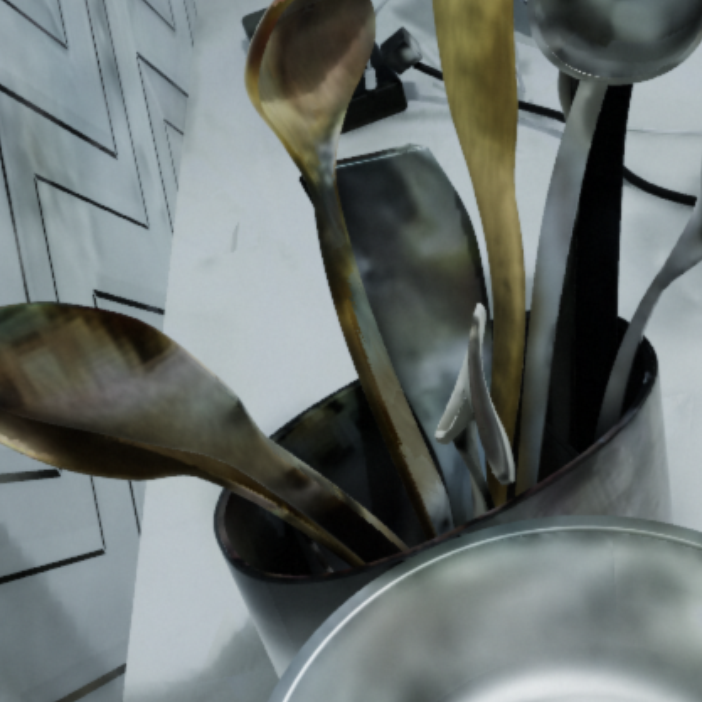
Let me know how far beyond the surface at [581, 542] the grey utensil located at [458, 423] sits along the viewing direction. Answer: about 23.3 centimetres
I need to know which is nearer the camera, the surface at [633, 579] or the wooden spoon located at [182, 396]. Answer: the surface at [633, 579]
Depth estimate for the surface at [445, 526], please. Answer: about 62.6 centimetres
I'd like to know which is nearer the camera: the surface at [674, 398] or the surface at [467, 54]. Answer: the surface at [467, 54]
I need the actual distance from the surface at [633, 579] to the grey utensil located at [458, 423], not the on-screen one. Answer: about 23.7 centimetres
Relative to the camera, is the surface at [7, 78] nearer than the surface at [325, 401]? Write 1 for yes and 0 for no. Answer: 0
